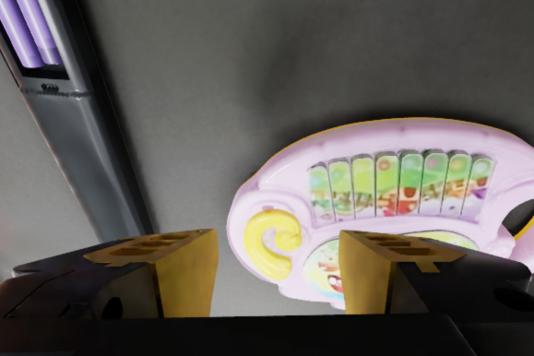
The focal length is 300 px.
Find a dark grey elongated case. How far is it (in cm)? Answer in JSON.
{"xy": [112, 191], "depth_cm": 18.6}
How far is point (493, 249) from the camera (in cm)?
17.9
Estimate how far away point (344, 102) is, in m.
0.157
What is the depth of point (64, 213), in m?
0.228
